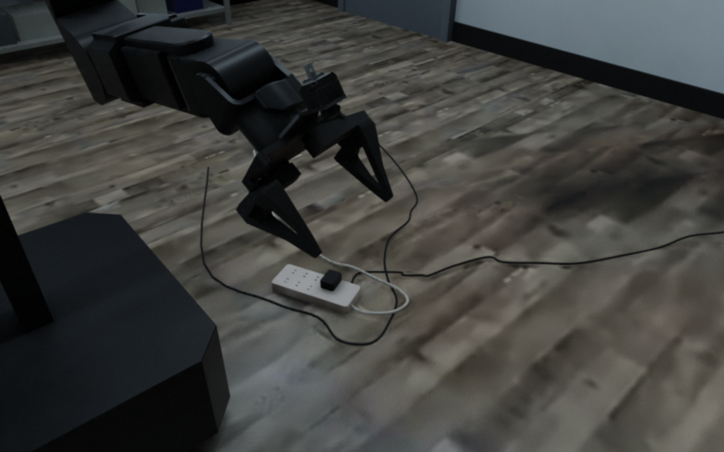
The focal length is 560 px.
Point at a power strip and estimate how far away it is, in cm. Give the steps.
Position in the image: (317, 291)
Endpoints: (280, 272), (358, 298)
Size in the image = sqrt((358 - 280)^2 + (298 - 272)^2) = 82 px
Actual size ≈ 23.2 cm
Depth = focal length * actual size / size in the image = 560 * 23.2 / 82 = 158.4 cm
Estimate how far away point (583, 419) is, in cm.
117.3
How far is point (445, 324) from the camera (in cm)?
140.2
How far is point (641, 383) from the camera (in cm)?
125.2
